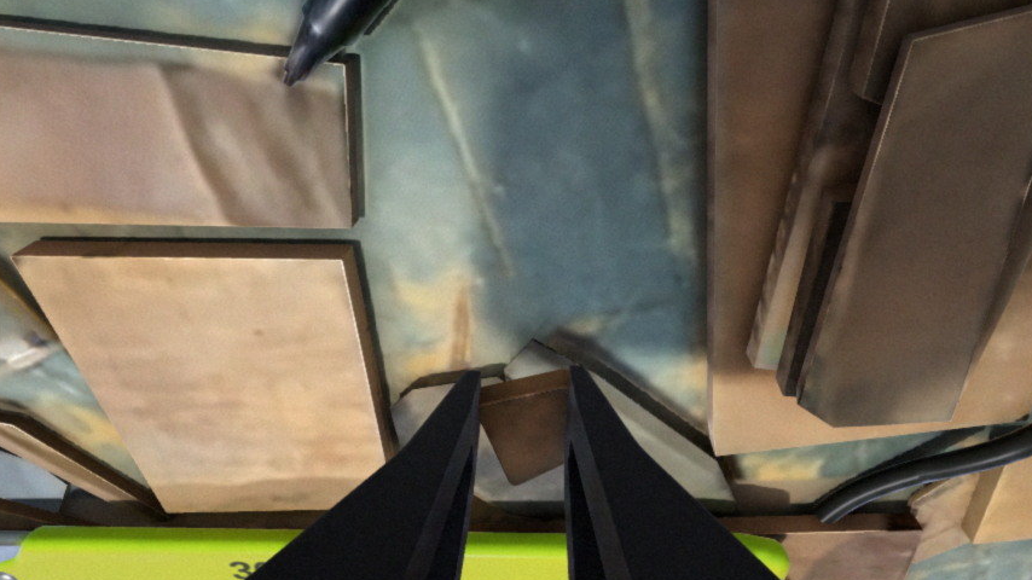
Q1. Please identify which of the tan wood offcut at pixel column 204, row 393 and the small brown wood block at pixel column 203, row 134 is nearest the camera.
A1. the small brown wood block

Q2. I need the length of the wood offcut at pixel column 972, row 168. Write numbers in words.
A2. ninety-three millimetres

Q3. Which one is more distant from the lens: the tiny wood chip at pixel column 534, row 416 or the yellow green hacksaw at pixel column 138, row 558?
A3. the yellow green hacksaw

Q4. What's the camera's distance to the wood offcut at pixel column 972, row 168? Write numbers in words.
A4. one hundred two millimetres

